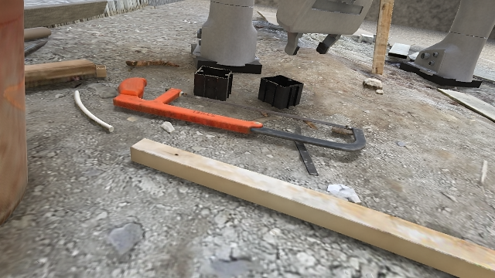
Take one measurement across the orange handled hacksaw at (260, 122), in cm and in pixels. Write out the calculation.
Real size ≈ 41.2 cm
Opposite edges: (117, 89), (364, 146)
Apparent size = √((364 - 117)² + (146 - 89)²) = 253 px
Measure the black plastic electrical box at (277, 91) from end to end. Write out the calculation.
Real size ≈ 8.7 cm
Opposite edges: (260, 87), (300, 97)
Apparent size = √((300 - 260)² + (97 - 87)²) = 41 px
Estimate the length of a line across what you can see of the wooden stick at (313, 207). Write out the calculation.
Real size ≈ 3.3 cm
Opposite edges: (309, 222), (319, 192)
Apparent size = √((319 - 309)² + (222 - 192)²) = 32 px
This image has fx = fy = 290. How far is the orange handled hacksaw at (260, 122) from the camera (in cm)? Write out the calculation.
Distance from the camera = focal length × real size / apparent size = 290 × 41.2 / 253 = 47.2 cm
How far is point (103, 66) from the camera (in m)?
0.59
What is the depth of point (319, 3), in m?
0.42
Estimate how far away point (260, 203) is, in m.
0.30
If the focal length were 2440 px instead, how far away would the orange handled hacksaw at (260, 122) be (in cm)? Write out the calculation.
Distance from the camera = focal length × real size / apparent size = 2440 × 41.2 / 253 = 397.3 cm
